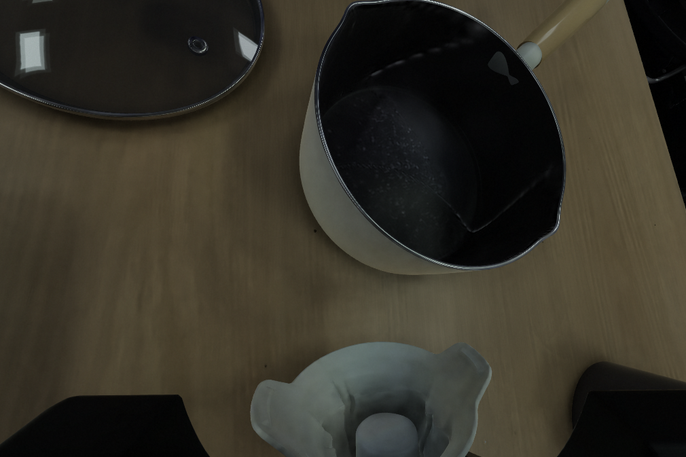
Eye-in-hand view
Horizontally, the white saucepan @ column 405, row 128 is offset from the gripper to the right.
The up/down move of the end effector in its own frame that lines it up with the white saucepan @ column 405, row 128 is 15.6 cm up.
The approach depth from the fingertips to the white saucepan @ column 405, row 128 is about 14.6 cm.
